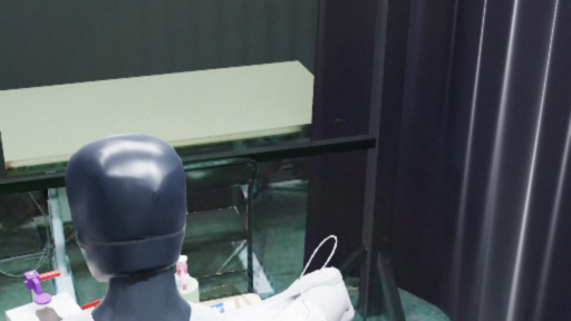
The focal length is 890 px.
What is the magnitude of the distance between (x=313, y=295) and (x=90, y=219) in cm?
54.3

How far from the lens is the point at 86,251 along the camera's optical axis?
4.341 ft

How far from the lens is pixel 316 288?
1.718 meters

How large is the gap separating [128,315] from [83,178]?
212 millimetres

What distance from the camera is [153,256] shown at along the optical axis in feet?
4.208

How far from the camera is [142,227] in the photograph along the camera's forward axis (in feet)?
4.120

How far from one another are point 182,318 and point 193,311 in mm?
34

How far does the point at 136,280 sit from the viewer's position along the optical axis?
129.5 cm

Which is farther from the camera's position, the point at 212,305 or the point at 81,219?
the point at 212,305

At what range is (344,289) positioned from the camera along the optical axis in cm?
176.3

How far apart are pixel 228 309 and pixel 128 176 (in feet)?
3.429

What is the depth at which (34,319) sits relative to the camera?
1907 mm

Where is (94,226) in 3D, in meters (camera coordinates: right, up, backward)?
(-0.274, -0.095, -1.269)

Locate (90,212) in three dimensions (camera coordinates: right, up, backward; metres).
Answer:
(-0.278, -0.074, -1.268)

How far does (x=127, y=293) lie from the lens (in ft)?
4.255

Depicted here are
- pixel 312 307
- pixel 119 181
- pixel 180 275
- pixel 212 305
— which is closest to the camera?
pixel 119 181

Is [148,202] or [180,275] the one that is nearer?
[148,202]

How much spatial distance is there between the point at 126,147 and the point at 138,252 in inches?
5.95

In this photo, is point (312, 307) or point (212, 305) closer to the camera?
point (312, 307)

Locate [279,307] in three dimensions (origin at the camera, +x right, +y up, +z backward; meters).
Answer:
(-0.012, -0.291, -1.759)

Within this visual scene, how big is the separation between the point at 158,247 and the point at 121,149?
0.500ft

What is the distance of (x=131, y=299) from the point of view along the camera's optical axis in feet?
4.260

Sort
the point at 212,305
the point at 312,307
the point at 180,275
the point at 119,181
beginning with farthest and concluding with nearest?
the point at 212,305 → the point at 180,275 → the point at 312,307 → the point at 119,181
